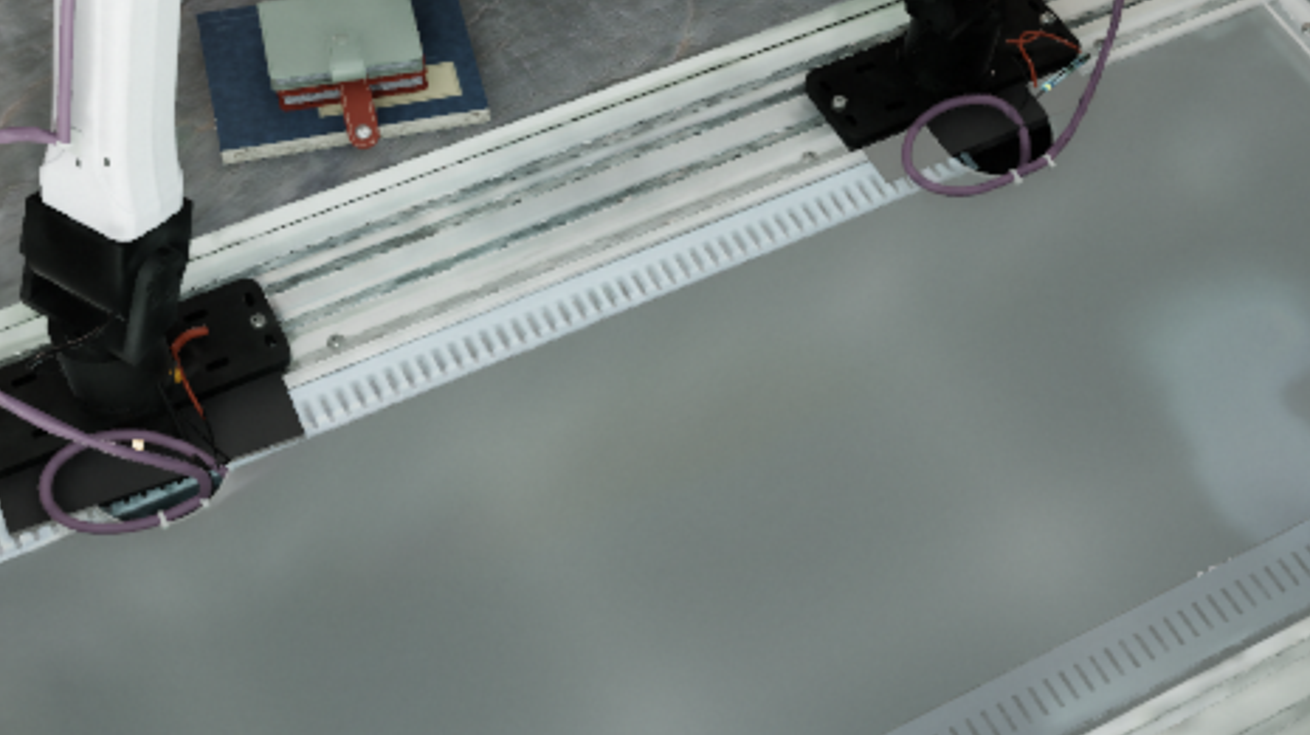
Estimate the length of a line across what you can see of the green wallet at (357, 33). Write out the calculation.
Physical size ≈ 10.3 cm
Endpoints: (265, 46), (416, 26)
Size in pixels = √((416 − 265)² + (46 − 26)²) = 152 px
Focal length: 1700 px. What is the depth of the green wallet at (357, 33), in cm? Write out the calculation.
Depth = focal length × physical size / size in pixels = 1700 × 10.3 / 152 = 115.2 cm
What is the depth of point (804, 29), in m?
1.258
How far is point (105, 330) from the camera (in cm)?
94.5
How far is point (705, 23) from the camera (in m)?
1.236
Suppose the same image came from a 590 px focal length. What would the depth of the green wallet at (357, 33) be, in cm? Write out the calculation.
Depth = focal length × physical size / size in pixels = 590 × 10.3 / 152 = 40.0 cm
